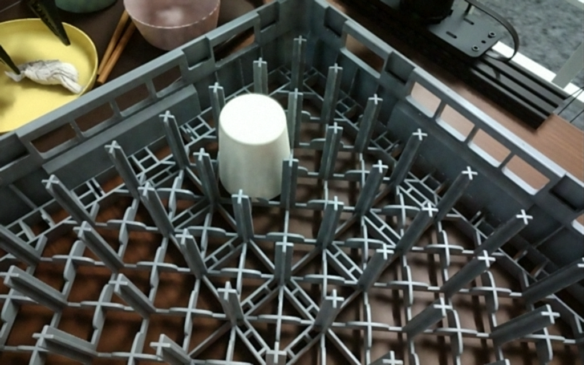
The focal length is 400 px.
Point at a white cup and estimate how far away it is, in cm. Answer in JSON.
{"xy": [243, 162], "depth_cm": 35.2}
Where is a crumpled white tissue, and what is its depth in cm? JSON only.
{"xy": [51, 74], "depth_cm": 46.5}
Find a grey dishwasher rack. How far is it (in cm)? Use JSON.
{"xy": [279, 39], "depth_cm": 47.8}
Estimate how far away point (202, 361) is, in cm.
32.3
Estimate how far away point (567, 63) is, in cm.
148.1
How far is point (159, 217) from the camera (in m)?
0.35
